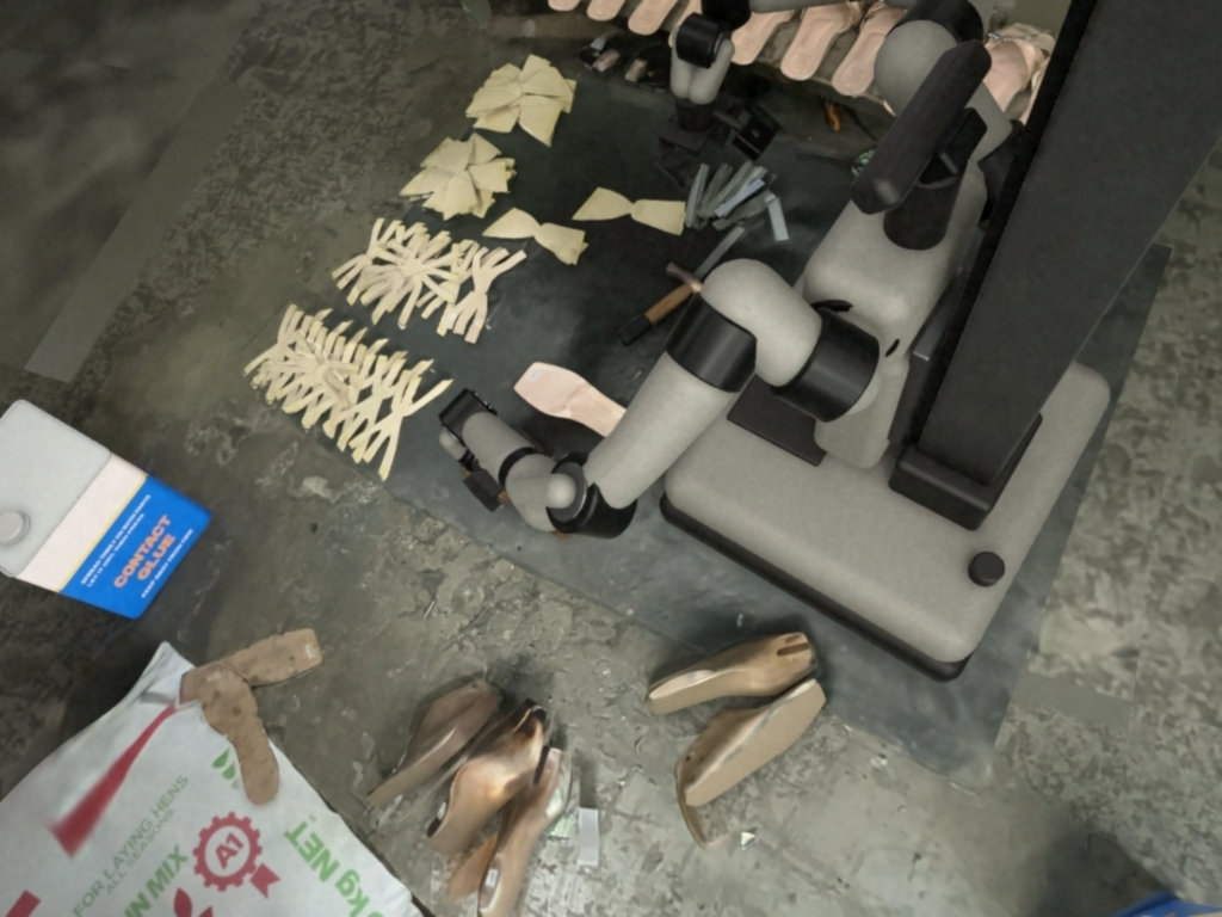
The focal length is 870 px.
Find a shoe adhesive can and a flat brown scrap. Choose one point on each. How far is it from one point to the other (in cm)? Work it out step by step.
Shoe adhesive can: pixel (104, 517), depth ≈ 133.9 cm
Flat brown scrap: pixel (296, 652), depth ≈ 141.4 cm
Gap in the image plane ≈ 35.1 cm
Depth gap = 141.4 − 133.9 = 7.5 cm
Total distance = √(gap in the image plane² + depth gap²) = √(35.1² + 7.5²) = 35.9 cm
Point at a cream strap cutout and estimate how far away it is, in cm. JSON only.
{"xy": [405, 408], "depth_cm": 156.3}
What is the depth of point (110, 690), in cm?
144.3
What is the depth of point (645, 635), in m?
1.339
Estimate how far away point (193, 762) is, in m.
1.357
